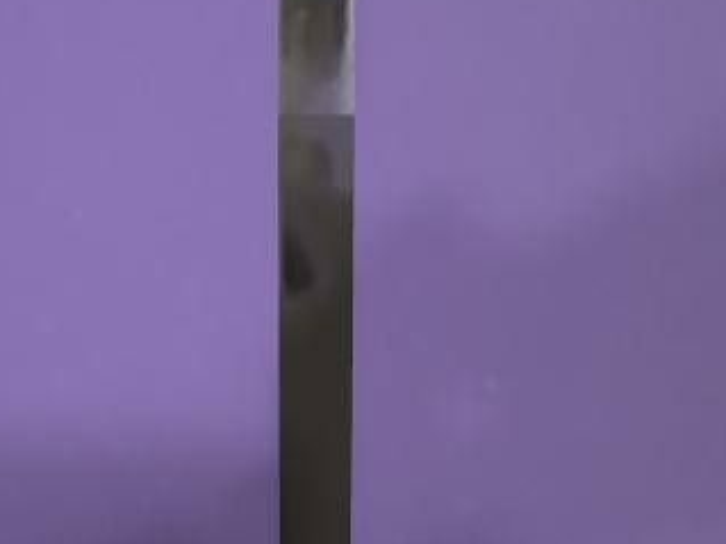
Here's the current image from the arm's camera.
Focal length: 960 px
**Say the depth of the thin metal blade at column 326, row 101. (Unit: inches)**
6.1 in

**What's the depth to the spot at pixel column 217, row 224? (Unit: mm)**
157 mm

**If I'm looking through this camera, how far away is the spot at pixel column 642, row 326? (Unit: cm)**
16.4 cm

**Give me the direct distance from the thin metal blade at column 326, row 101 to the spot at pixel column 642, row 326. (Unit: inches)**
2.6 in

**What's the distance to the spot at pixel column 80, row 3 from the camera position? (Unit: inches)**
6.0 in

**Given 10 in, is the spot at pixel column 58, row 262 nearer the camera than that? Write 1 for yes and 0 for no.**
1

